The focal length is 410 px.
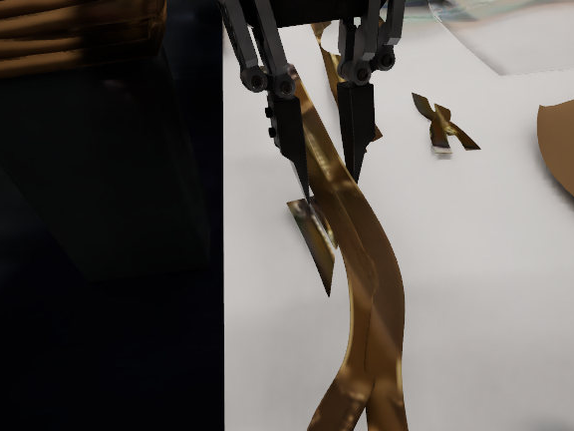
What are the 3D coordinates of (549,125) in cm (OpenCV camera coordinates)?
(21.2, -7.3, 31.4)

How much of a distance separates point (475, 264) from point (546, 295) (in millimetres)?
42

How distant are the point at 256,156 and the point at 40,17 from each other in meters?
0.573

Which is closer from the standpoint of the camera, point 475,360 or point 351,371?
point 351,371

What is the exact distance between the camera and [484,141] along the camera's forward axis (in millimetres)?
330

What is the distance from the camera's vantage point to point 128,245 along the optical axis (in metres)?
1.055

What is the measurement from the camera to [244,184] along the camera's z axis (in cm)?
31.0

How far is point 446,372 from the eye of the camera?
0.671ft

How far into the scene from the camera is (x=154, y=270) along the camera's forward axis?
1141 mm

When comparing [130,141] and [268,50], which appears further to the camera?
[130,141]

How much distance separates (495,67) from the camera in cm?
41.0

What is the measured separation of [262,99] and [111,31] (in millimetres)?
451

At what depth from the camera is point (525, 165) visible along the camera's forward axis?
307mm

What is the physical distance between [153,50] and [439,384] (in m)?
0.680

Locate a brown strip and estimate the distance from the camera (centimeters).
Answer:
[363, 385], 13.7 centimeters

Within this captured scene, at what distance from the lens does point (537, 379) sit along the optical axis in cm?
19.9

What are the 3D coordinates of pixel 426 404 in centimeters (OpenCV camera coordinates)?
(6.8, 9.2, 19.5)

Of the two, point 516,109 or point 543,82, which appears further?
point 543,82
